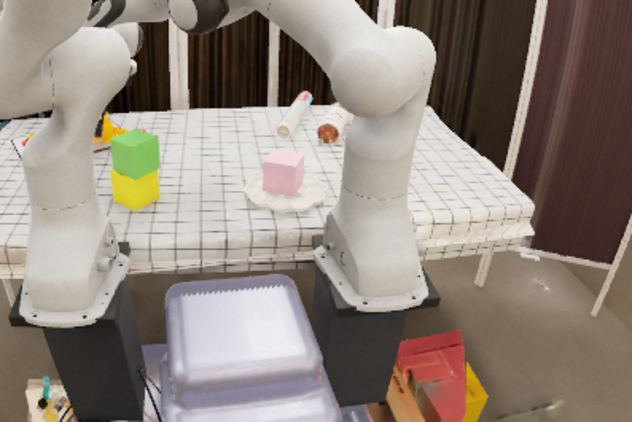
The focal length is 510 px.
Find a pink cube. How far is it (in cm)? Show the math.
Pixel: (276, 180)
Endpoints: (279, 194), (286, 151)
Size in pixels = √((286 − 279)² + (194 − 151)²) = 44 px
True size ≈ 9.0 cm
Distance = focal length × true size ÷ size in pixels = 510 × 9.0 ÷ 44 = 104.3 cm
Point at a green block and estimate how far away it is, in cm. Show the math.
Pixel: (139, 152)
Endpoints: (111, 156), (159, 152)
Size in pixels = √((159 − 111)² + (156 − 152)²) = 48 px
True size ≈ 9.6 cm
Distance = focal length × true size ÷ size in pixels = 510 × 9.6 ÷ 48 = 102.0 cm
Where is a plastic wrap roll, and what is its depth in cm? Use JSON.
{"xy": [290, 125], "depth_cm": 134.4}
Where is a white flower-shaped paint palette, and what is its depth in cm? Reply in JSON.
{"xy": [309, 196], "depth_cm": 106.1}
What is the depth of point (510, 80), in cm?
163.8
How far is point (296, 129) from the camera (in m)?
1.42
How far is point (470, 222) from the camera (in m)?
1.06
